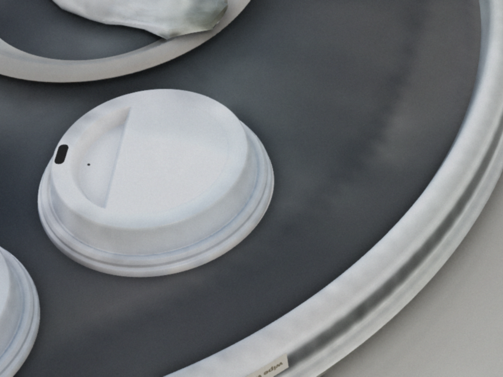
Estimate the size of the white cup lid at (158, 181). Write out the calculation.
Real span ≈ 9.1 cm
Edges: (40, 220), (264, 146)
Apparent span = sqrt((264 - 40)^2 + (220 - 146)^2) = 236 px
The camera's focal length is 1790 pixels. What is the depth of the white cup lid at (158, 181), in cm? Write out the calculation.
Distance = focal length * real span / apparent span = 1790 * 9.1 / 236 = 69.0 cm
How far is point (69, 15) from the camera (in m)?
0.782
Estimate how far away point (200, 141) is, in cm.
69.1
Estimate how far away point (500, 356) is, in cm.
65.2
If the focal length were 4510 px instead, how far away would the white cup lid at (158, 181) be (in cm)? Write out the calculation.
Distance = focal length * real span / apparent span = 4510 * 9.1 / 236 = 173.9 cm
